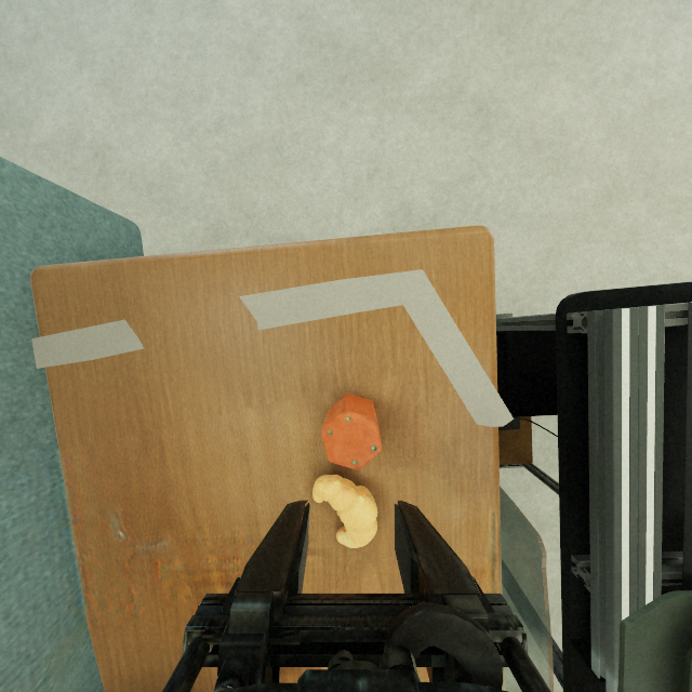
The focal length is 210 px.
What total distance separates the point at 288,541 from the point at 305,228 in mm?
938

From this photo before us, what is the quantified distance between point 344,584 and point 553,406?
43.2 centimetres

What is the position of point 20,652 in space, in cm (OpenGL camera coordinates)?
(-26.8, -25.2, -17.4)

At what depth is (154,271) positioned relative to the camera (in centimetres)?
18.3

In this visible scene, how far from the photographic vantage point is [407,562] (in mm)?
83

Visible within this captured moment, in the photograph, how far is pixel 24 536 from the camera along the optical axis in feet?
0.59

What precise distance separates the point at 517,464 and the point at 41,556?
1022 millimetres

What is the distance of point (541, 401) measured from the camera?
1.252 feet

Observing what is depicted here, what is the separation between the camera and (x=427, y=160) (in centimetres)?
80.0

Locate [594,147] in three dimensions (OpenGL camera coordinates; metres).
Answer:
(0.904, 0.723, -0.772)

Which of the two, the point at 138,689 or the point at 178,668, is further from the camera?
the point at 138,689

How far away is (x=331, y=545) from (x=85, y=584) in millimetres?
248

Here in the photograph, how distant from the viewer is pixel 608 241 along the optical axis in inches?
31.23

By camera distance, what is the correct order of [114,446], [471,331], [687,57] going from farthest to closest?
[687,57] > [114,446] > [471,331]

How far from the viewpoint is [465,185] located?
0.80 m

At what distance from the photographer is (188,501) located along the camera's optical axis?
0.20 m

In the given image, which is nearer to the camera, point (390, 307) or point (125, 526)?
point (390, 307)

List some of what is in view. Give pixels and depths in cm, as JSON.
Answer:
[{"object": "toy croissant", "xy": [364, 508], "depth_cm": 16.2}, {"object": "hexagonal block", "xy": [360, 425], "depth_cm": 14.4}]
